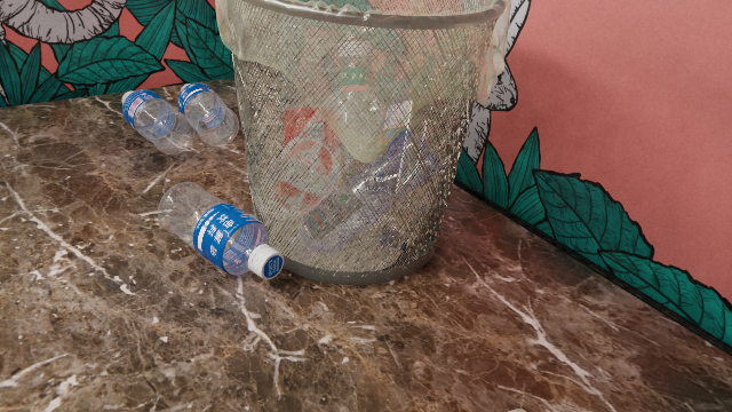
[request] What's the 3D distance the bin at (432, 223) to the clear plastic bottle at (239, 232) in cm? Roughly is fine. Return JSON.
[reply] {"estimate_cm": 20}
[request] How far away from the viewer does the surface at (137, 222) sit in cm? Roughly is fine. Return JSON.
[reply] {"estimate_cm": 67}
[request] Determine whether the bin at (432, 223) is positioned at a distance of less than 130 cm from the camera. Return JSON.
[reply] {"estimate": true}
